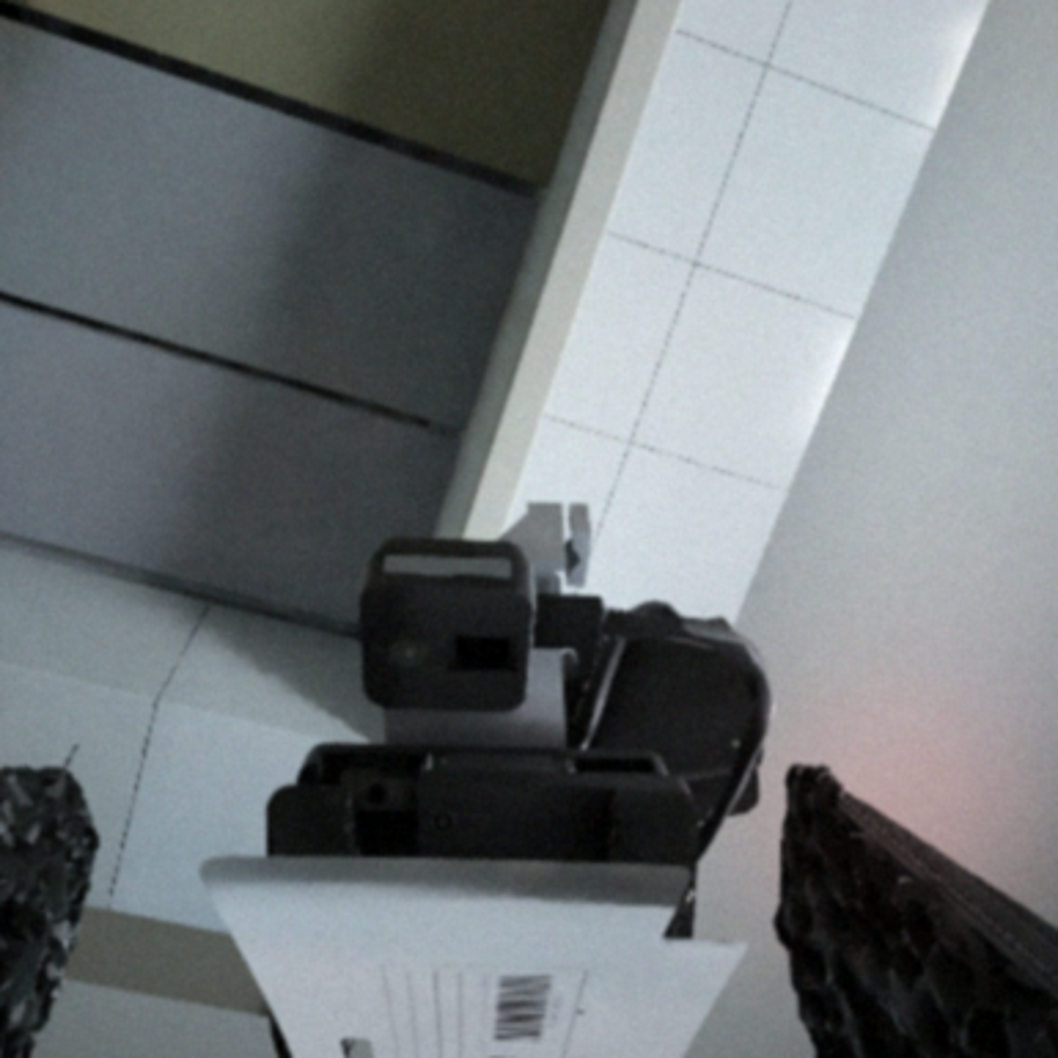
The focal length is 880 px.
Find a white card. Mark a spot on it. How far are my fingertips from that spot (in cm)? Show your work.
Where the fingertips would meet: at (434, 814), depth ≈ 9.7 cm
White card: at (550, 1053), depth ≈ 14.0 cm
Ahead = object depth - fingertip depth = 14.0 - 9.7 = 4.3 cm
Right of the fingertips ≈ 1.6 cm
Down from the fingertips ≈ 5.4 cm
Total distance = √(ahead² + right² + down²) = √(4.3² + 1.6² + 5.4²) = 7.1 cm
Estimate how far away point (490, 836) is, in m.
0.225
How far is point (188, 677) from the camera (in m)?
0.765
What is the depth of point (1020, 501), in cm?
158.1
